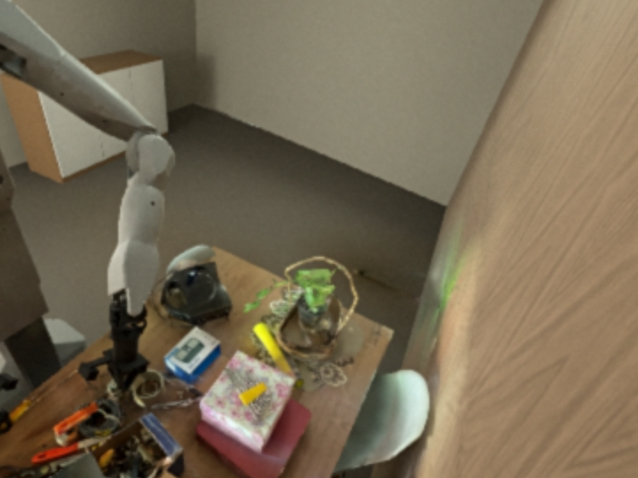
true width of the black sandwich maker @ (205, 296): 0.22 metres.
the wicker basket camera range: 1.25 metres.
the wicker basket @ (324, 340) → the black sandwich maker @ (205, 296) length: 0.42 metres.
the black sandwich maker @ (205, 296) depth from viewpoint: 1.26 metres.
